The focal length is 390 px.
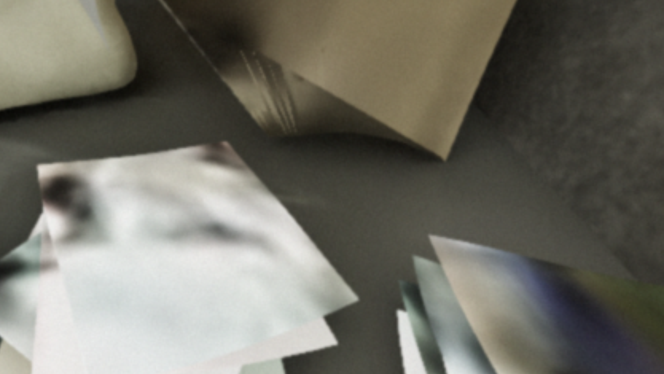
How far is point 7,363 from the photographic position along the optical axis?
52mm

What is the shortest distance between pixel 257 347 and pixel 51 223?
46mm

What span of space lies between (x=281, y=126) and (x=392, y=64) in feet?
0.138

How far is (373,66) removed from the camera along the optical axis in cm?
12.4

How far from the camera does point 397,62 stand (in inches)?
5.06

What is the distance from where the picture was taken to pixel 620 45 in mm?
181

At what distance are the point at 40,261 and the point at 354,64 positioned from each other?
0.312ft

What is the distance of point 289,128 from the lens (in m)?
0.146

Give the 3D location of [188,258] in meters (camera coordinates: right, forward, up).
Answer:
(-0.028, 0.070, -0.013)

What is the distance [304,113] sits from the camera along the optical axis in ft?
0.446

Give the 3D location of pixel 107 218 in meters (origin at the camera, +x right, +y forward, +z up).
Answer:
(-0.046, 0.071, -0.007)

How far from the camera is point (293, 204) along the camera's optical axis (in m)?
0.124

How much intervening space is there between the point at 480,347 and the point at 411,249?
0.053 meters

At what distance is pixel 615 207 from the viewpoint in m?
0.170

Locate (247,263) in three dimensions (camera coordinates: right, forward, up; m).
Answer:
(-0.017, 0.075, -0.015)

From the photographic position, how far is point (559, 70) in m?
0.204

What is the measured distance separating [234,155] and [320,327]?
0.049 meters
